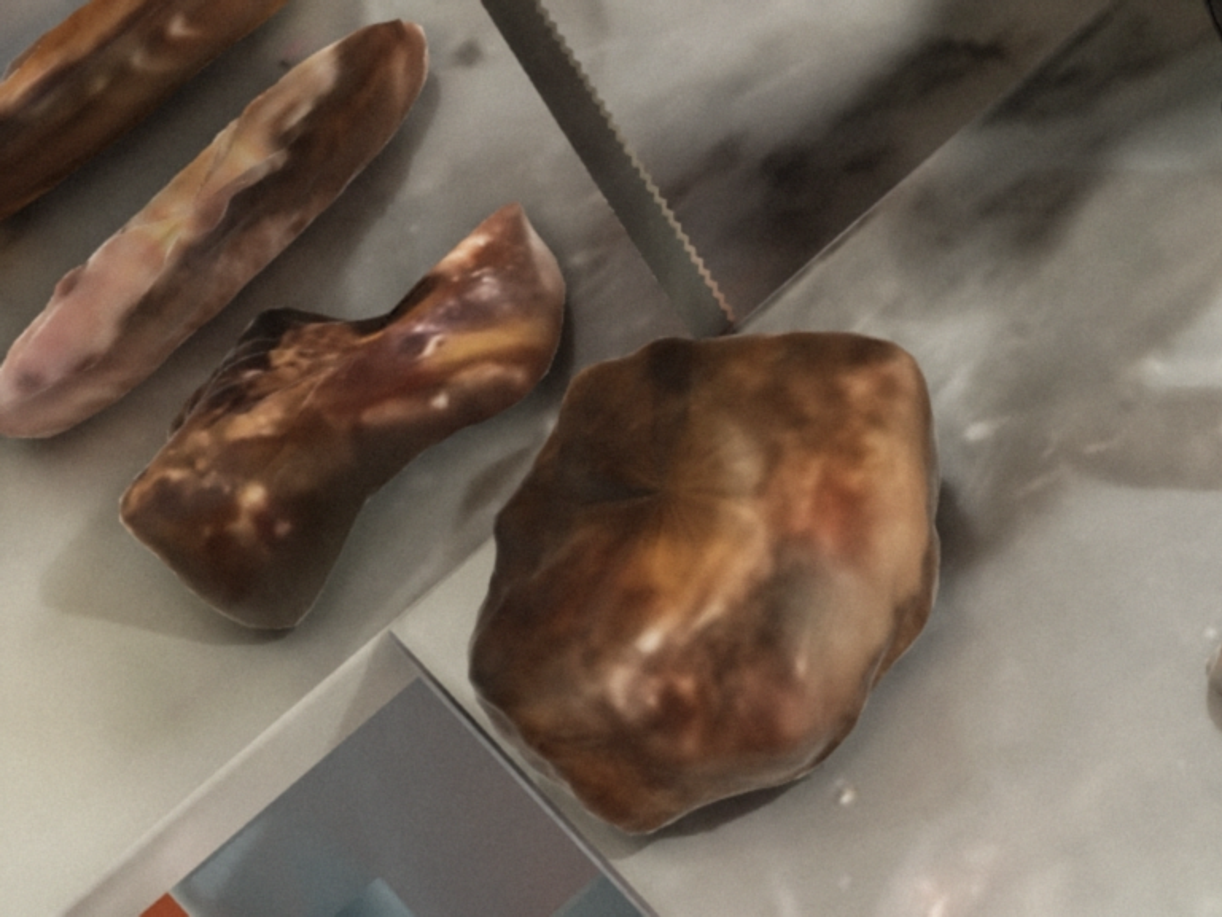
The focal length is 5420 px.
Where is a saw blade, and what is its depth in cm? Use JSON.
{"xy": [630, 177], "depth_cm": 165.5}
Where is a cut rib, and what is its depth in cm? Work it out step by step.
Pixel: (314, 139)
Edges: (168, 184), (254, 276)
Size in the image = sqrt((254 - 168)^2 + (276 - 184)^2) = 126 px
Real size: about 4.2 cm
Depth = focal length * real size / size in the image = 5420 * 4.2 / 126 = 180.7 cm
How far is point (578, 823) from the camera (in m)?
1.630
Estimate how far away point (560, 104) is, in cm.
162.0
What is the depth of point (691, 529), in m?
1.595
